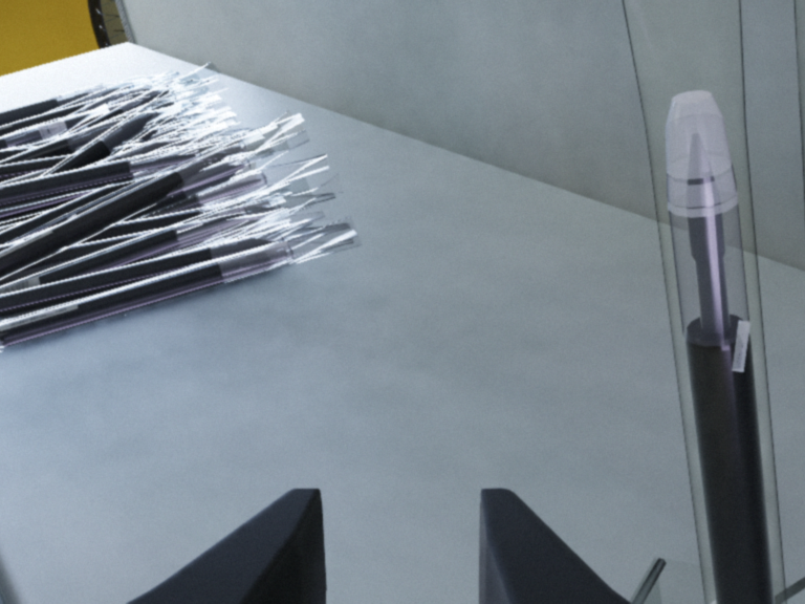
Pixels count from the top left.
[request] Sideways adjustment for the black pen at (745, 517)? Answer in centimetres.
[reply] 4.7 cm to the right.
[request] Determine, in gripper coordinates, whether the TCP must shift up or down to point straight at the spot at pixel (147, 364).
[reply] Down.
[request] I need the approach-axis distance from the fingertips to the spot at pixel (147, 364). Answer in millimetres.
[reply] 284 mm.
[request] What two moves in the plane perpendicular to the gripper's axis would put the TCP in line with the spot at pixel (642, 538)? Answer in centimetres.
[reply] 5.2 cm to the right, 10.2 cm down.
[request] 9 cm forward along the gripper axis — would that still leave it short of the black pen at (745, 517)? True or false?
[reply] False.
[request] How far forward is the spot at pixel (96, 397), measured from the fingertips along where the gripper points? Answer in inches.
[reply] 10.4 in.
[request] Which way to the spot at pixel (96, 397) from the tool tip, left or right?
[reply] Left.
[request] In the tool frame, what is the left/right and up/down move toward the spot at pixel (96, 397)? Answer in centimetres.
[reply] 11.9 cm to the left, 13.1 cm down.
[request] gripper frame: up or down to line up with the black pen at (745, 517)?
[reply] Down.
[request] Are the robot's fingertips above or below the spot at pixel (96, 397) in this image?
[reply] Below.
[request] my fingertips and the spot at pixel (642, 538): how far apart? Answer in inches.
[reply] 7.1 in.
